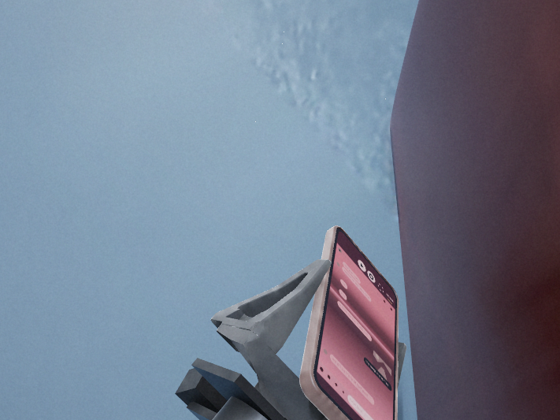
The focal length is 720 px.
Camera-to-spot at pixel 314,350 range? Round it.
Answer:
15 inches.
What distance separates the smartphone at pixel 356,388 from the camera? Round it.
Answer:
16 inches.
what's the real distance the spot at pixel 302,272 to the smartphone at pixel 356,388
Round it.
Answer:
3 inches.
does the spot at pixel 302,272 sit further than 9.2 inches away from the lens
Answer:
Yes.
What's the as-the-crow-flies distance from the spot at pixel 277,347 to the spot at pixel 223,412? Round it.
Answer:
2 inches.
